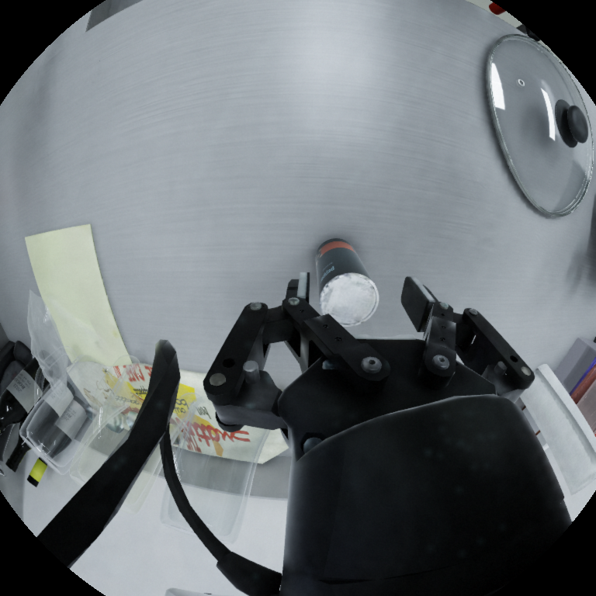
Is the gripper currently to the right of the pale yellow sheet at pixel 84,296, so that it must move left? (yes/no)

yes

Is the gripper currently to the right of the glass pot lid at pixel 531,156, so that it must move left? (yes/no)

no

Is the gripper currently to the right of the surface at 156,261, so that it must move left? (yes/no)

yes

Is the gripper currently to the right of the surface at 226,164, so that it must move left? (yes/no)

yes

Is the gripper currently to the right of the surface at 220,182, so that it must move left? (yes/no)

yes

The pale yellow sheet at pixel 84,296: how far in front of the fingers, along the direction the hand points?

Looks like 6.1 centimeters.

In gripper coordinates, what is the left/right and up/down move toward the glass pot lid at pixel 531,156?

It's 20.5 centimeters to the right and 13.5 centimeters up.

